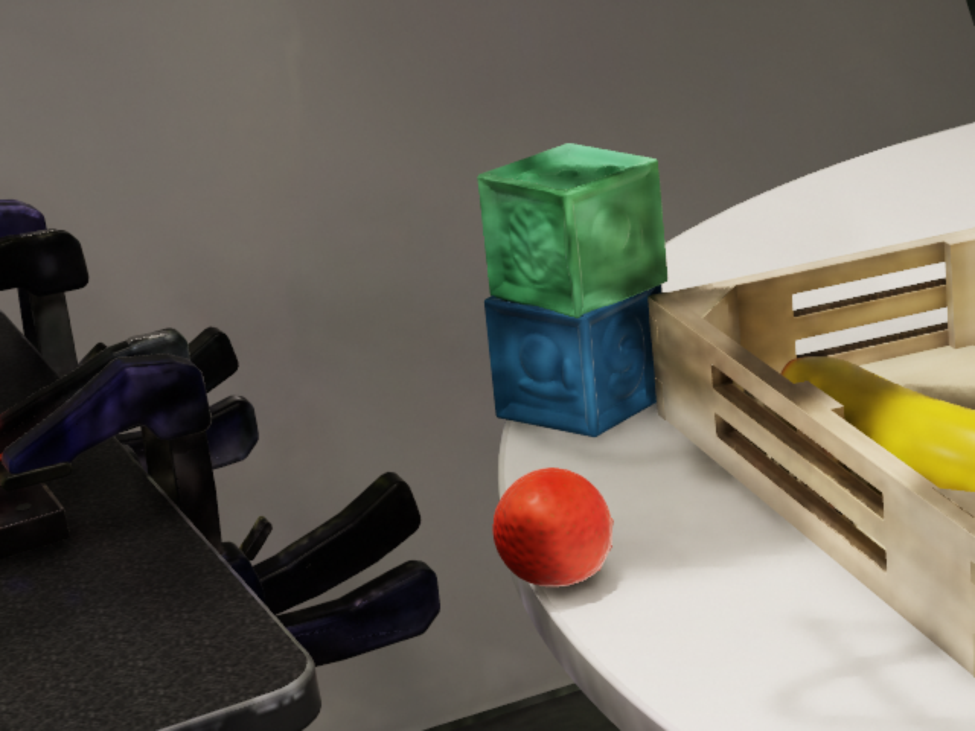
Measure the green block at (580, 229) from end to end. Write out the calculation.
Real span ≈ 7.4 cm
Edges: (484, 239), (662, 221)
Span in the image = √((662 − 484)² + (239 − 221)²) = 179 px
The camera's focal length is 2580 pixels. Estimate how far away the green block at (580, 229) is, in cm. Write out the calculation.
Depth = focal length × real span ÷ span in the image = 2580 × 7.4 ÷ 179 = 106.7 cm
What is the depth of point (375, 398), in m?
2.268
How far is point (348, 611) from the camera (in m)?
1.051
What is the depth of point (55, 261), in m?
1.177
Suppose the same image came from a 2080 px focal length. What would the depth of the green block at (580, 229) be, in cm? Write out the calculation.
Depth = focal length × real span ÷ span in the image = 2080 × 7.4 ÷ 179 = 86.0 cm
